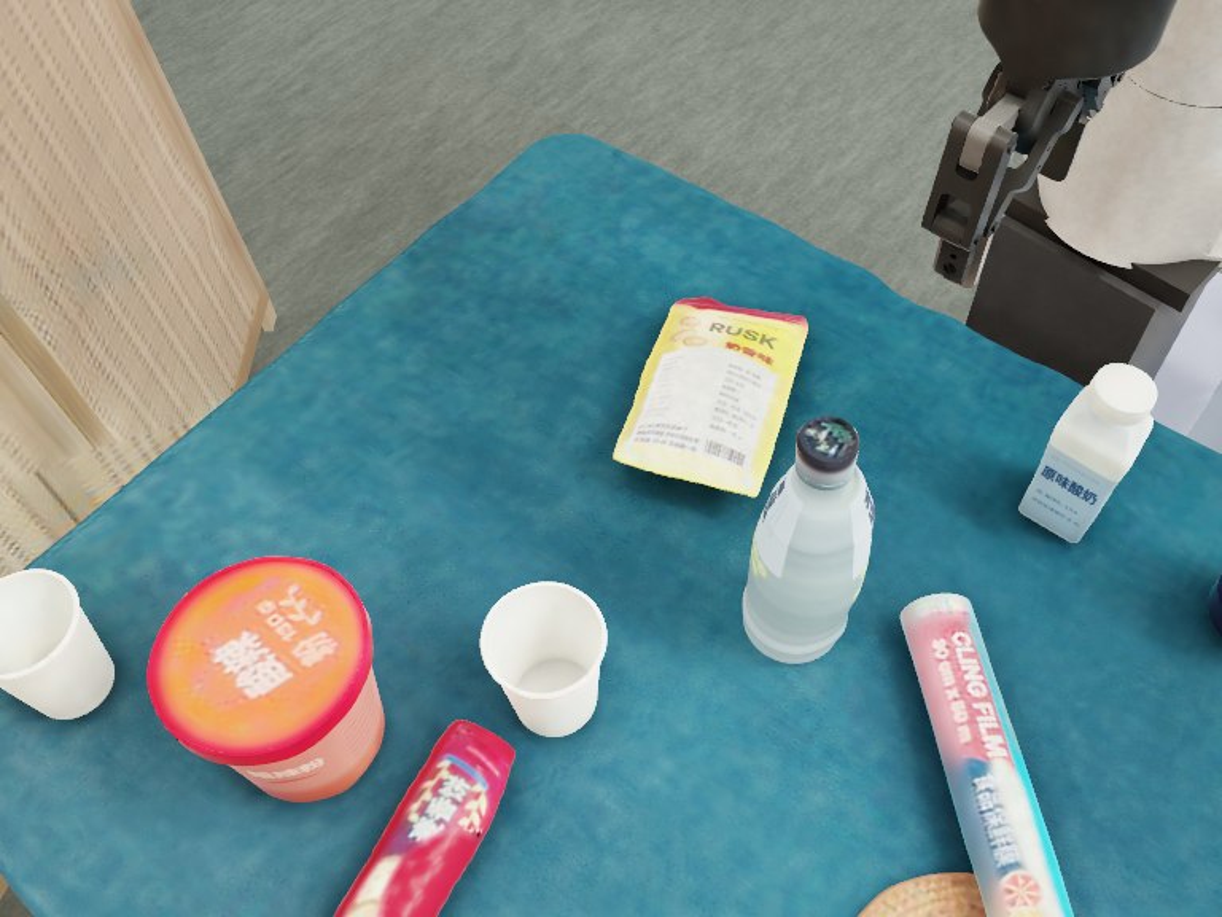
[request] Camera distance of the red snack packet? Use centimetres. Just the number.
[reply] 65.2
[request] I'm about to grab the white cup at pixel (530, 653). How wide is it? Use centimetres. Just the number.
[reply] 6.8
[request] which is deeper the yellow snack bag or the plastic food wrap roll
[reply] yellow snack bag
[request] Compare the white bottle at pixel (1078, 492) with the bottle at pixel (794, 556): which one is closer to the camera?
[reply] bottle
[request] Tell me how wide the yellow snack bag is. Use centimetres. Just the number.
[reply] 10.4
